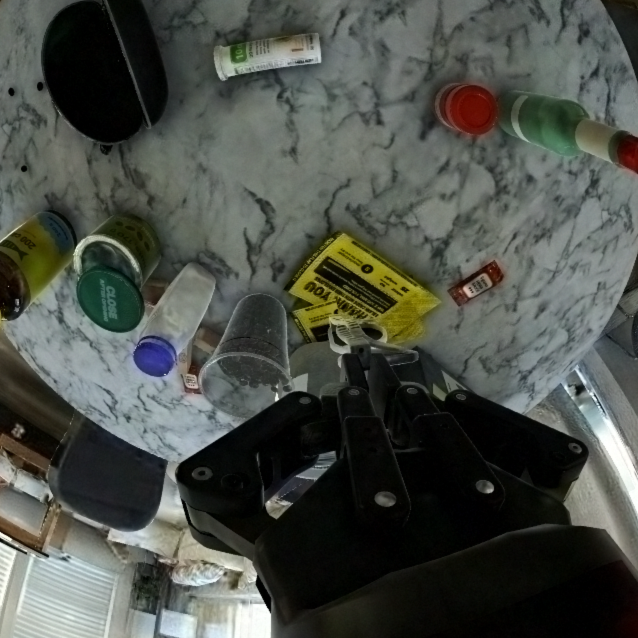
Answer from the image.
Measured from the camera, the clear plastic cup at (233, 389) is 37.3 cm away.
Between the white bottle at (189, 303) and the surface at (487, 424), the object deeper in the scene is the white bottle at (189, 303).
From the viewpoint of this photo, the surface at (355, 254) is 35.1 cm away.
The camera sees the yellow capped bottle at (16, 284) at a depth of 24.8 cm.
